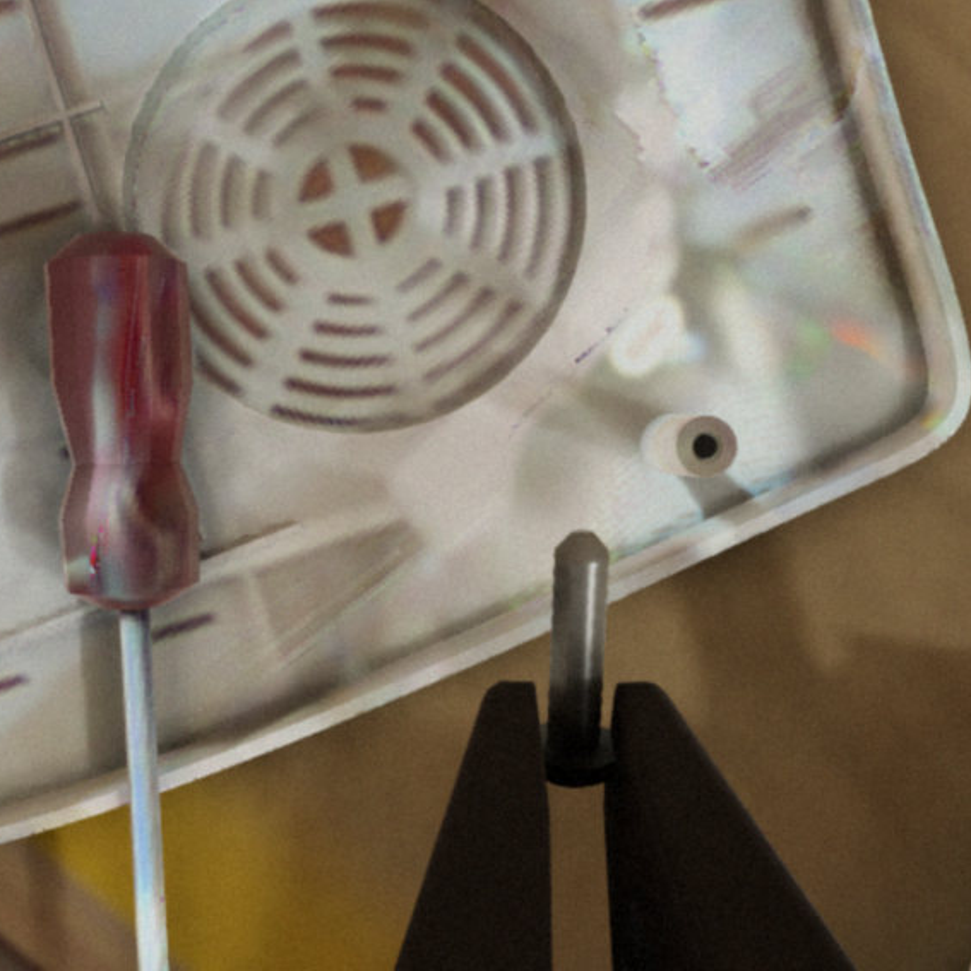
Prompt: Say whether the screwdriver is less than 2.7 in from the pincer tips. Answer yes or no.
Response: no

